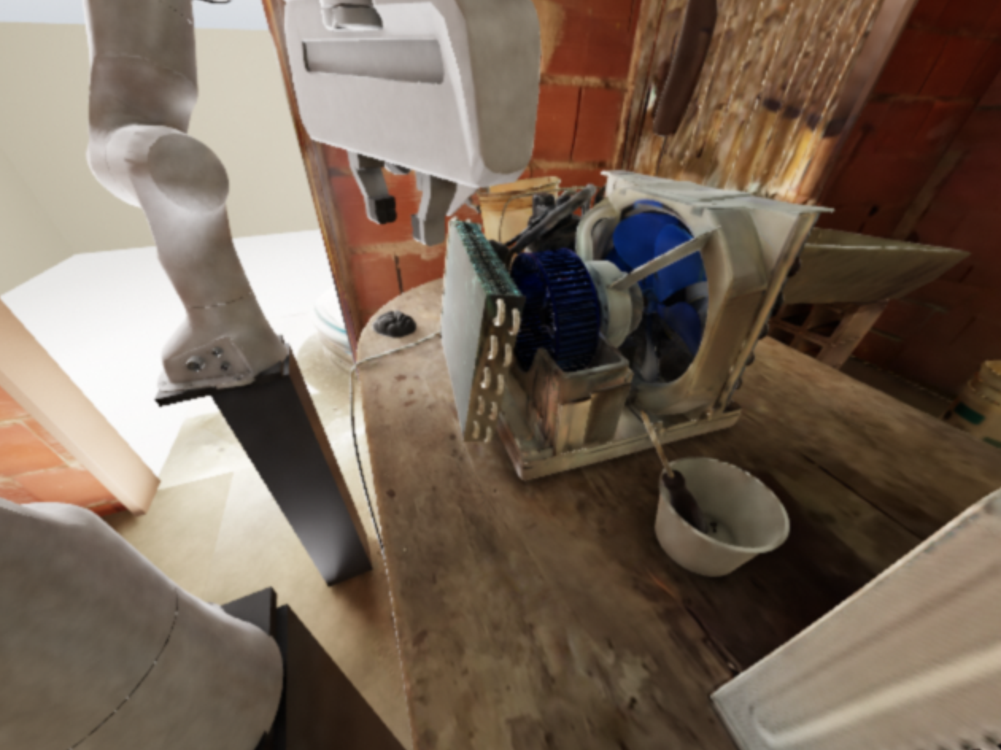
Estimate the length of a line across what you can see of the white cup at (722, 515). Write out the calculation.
Actual size ≈ 12.1 cm
Edge pixels: (717, 576), (728, 464)
Apparent size = sqrt((728 - 717)^2 + (576 - 464)^2) = 113 px
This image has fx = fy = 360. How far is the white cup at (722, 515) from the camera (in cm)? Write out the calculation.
Depth = focal length * actual size / apparent size = 360 * 12.1 / 113 = 38.5 cm
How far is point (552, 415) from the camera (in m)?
0.466
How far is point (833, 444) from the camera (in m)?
0.542
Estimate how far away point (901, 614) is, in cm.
16.9
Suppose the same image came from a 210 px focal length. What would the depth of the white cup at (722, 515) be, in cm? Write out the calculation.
Depth = focal length * actual size / apparent size = 210 * 12.1 / 113 = 22.5 cm
